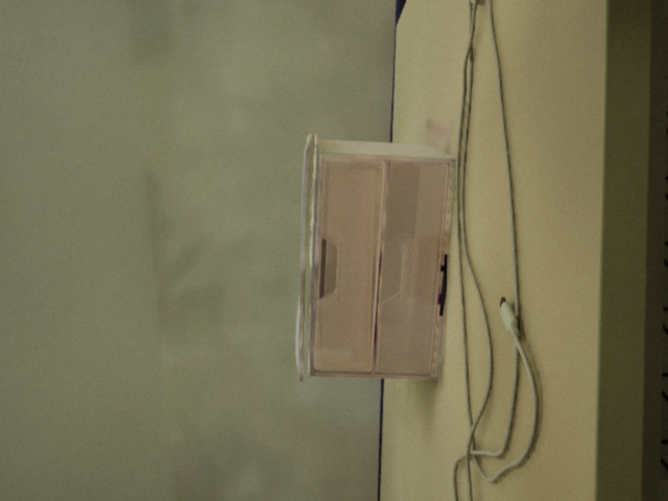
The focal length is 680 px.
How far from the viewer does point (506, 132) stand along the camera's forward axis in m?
0.494

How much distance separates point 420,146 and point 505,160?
11.49 inches

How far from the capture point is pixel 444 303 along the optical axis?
2.241 feet

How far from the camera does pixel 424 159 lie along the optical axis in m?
0.648

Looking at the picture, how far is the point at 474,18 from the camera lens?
581 mm

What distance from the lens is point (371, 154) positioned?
0.646m

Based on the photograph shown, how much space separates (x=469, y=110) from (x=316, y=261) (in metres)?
0.202

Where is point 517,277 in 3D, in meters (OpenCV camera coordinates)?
(0.122, 0.018, 0.454)

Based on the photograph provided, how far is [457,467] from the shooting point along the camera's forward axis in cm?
59.3

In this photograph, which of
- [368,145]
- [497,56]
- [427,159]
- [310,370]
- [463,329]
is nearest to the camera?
[497,56]

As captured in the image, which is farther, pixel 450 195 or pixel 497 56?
pixel 450 195

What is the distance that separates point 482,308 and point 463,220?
10.5 cm

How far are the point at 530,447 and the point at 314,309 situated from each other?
305mm

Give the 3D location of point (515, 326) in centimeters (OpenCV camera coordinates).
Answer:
(11.7, 4.9, 44.2)

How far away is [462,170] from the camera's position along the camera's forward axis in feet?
2.020

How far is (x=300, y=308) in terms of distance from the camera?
67.0 cm

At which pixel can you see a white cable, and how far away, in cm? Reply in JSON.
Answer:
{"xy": [464, 341], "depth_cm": 58.5}
